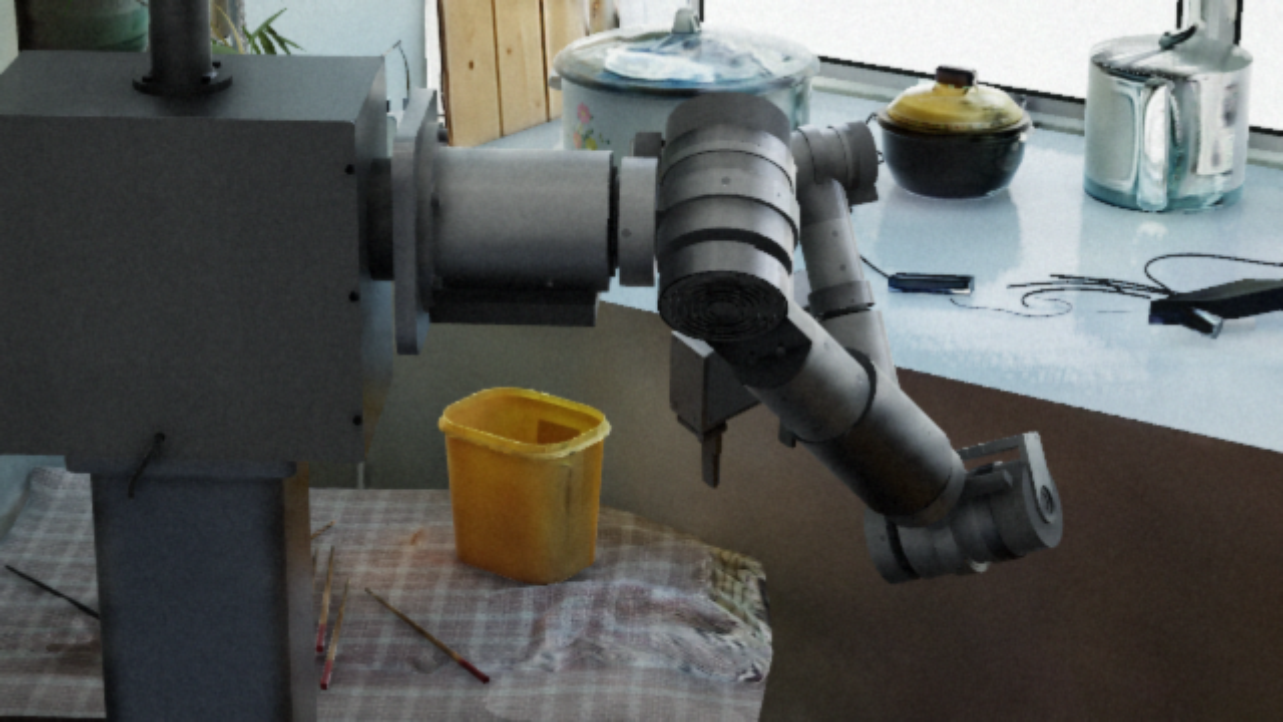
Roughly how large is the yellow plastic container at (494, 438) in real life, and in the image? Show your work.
Actual size ≈ 18.6 cm
Opposite edges: (507, 577), (528, 389)
Size in pixels = √((528 - 507)² + (577 - 389)²) = 189 px
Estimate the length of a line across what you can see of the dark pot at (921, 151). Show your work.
Actual size ≈ 15.4 cm
Opposite edges: (882, 151), (1024, 155)
Size in pixels = √((1024 - 882)² + (155 - 151)²) = 142 px
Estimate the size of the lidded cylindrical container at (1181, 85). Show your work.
Actual size ≈ 20.0 cm
Opposite edges: (1161, 208), (1172, 30)
Size in pixels = √((1172 - 1161)² + (208 - 30)²) = 178 px
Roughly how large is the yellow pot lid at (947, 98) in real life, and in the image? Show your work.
Actual size ≈ 12.2 cm
Opposite edges: (898, 98), (1009, 98)
Size in pixels = 1009 - 898 = 111 px
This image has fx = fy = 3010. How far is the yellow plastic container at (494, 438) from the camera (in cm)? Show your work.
Distance = focal length × actual size / size in pixels = 3010 × 18.6 / 189 = 296.2 cm
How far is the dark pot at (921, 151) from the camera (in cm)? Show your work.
Distance = focal length × actual size / size in pixels = 3010 × 15.4 / 142 = 326.4 cm
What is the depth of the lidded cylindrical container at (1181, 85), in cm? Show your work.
Distance = focal length × actual size / size in pixels = 3010 × 20.0 / 178 = 338.2 cm
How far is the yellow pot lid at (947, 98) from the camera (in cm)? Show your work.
Distance = focal length × actual size / size in pixels = 3010 × 12.2 / 111 = 330.8 cm
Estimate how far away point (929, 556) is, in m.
2.380
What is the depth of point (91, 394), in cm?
214.7
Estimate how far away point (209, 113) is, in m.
2.081
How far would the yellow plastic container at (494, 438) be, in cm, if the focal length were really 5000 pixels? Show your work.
Distance = focal length × actual size / size in pixels = 5000 × 18.6 / 189 = 492.1 cm
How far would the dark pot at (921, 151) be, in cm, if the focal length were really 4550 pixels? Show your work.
Distance = focal length × actual size / size in pixels = 4550 × 15.4 / 142 = 493.5 cm
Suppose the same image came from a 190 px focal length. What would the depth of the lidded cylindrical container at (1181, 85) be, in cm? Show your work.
Distance = focal length × actual size / size in pixels = 190 × 20.0 / 178 = 21.3 cm
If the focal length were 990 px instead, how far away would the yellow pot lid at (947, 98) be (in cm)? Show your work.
Distance = focal length × actual size / size in pixels = 990 × 12.2 / 111 = 108.8 cm
